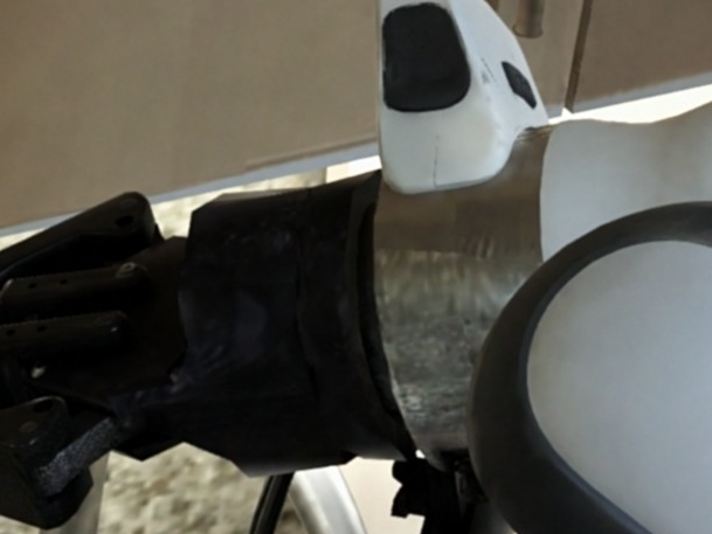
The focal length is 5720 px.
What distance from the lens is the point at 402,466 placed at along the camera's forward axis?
5.167ft

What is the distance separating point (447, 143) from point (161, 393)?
0.329 feet

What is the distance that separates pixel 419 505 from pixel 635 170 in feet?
0.502

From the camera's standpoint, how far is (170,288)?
1.539m

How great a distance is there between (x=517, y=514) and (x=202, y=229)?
0.187 meters

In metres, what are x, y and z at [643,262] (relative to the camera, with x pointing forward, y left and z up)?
(1.350, -0.068, 0.001)

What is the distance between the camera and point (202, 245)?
1503 millimetres

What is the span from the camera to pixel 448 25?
58.89 inches

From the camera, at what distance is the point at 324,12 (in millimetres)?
1875

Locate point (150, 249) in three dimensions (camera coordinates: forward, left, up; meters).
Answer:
(1.562, 0.056, 0.005)

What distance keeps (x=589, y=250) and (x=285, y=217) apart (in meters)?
0.158

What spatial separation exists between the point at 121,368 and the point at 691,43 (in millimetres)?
513

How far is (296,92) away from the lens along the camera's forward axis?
1.889 m

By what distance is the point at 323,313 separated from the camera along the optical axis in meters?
1.483

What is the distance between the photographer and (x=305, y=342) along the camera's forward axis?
1.486 meters

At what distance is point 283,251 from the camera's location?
149.3cm

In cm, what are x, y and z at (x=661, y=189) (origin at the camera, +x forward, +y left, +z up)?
(145.8, -7.8, 2.0)
